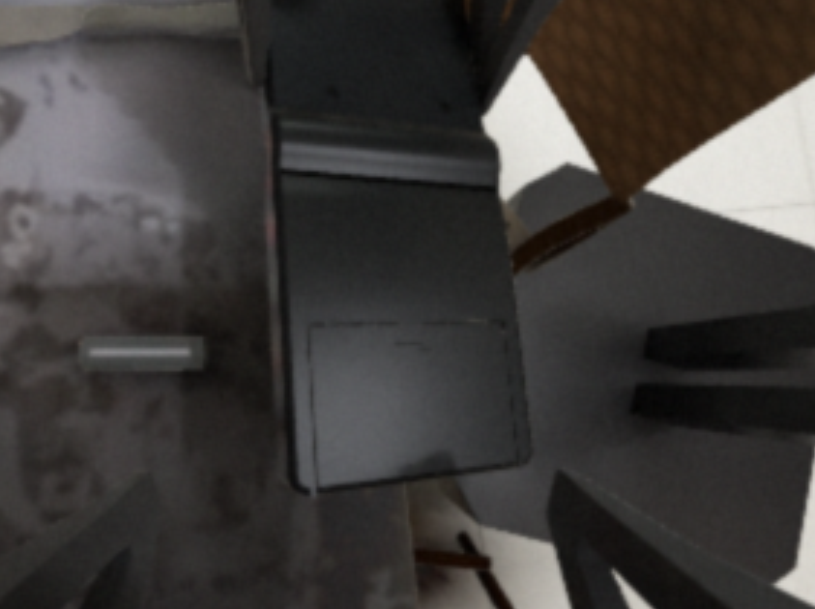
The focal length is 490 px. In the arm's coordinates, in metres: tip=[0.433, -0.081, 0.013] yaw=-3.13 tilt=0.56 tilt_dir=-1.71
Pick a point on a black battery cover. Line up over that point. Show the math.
Black battery cover: pixel (366, 395)
Where the gripper would land: (348, 473)
Error right in the picture ≈ 0.005 m
Error up in the picture ≈ 0.020 m
Picture right, in the arm's axes = (cos(yaw), sin(yaw)) = (cos(-3.13), sin(-3.13)) = (-1.000, -0.012)
Picture up, in the arm's axes = (-sin(yaw), cos(yaw)) = (0.012, -1.000)
Move = error right * picture right + error up * picture up = 0.005 * (-1.000, -0.012) + 0.020 * (0.012, -1.000) = (-0.005, -0.020) m
Goal = tip + move = (0.433, -0.081) + (-0.005, -0.020) = (0.428, -0.101) m
Distance to move = sqrt((-0.005)^2 + (-0.020)^2) = 0.021 m
Already lined up (within 0.02 m)? 0.021 >= 0.02, so no
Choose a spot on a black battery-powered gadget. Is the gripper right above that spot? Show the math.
Black battery-powered gadget: pixel (355, 143)
Where the gripper would land: (348, 473)
Error right in the picture ≈ 0.002 m
Error up in the picture ≈ 0.093 m
Picture right, in the arm's axes = (cos(yaw), sin(yaw)) = (cos(-3.13), sin(-3.13)) = (-1.000, -0.012)
Picture up, in the arm's axes = (-sin(yaw), cos(yaw)) = (0.012, -1.000)
Move = error right * picture right + error up * picture up = 0.002 * (-1.000, -0.012) + 0.093 * (0.012, -1.000) = (-0.001, -0.093) m
Goal = tip + move = (0.433, -0.081) + (-0.001, -0.093) = (0.432, -0.174) m
Distance to move = sqrt((-0.001)^2 + (-0.093)^2) = 0.093 m
Lined up (within 0.02 m)? 0.093 >= 0.02, so no
